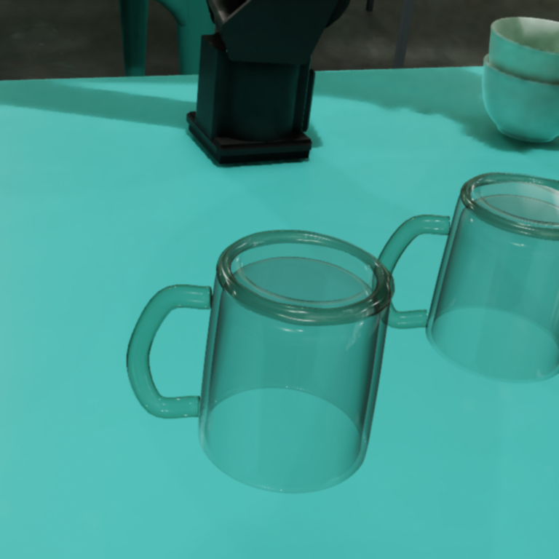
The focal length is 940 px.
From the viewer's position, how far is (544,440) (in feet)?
1.23

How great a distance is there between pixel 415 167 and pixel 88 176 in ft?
0.69

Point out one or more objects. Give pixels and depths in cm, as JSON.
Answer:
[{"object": "clear glass mug", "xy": [290, 302], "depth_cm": 30.1}, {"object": "white bowl", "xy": [537, 111], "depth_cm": 65.3}]

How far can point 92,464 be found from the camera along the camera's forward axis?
335 mm

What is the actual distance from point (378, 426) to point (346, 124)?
34.7cm

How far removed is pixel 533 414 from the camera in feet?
1.28

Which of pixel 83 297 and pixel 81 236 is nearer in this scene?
pixel 83 297

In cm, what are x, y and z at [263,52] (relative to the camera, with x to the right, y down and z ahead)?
(-0.9, -13.1, 54.3)

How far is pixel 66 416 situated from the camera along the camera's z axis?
0.36 meters

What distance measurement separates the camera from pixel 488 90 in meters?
0.67

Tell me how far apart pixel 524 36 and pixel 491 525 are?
471mm

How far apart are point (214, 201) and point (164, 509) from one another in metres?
0.25

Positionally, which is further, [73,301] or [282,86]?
[282,86]

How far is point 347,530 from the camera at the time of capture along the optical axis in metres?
0.32

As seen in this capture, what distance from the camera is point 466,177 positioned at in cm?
60.9

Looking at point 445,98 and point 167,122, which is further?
point 445,98

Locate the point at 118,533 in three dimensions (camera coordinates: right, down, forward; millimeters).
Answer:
(-53, 83, 307)

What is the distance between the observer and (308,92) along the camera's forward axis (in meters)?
0.60
